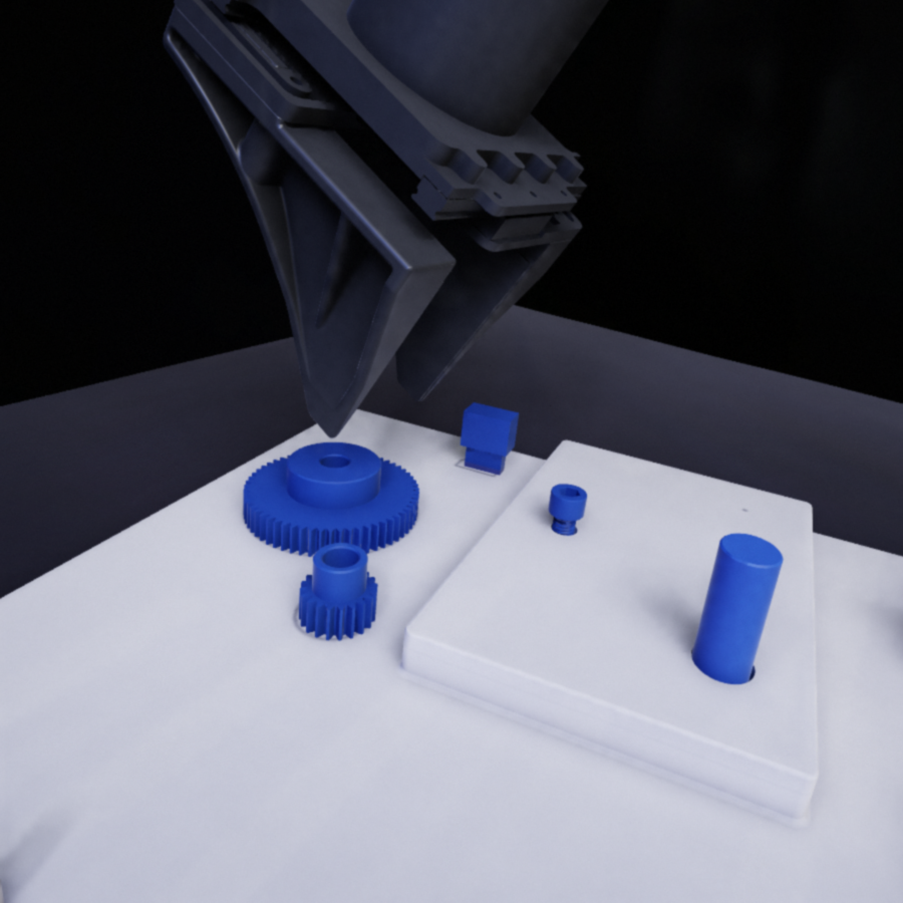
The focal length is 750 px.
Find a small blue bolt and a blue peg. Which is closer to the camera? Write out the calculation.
Small blue bolt: at (564, 524), depth ≈ 25.3 cm
Blue peg: at (746, 605), depth ≈ 18.6 cm
Compare the depths: 18.6 < 25.3
Closer to the camera: blue peg
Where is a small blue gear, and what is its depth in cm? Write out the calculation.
Location: (350, 590)
Opposite edges: (338, 543), (338, 641)
Apparent size = 641 - 543 = 98 px
Actual size ≈ 2.7 cm
Distance from the camera = focal length · actual size / apparent size = 750 · 2.7 / 98 = 20.7 cm
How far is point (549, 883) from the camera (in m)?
0.151
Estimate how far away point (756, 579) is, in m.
0.184
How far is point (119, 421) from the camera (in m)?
0.338
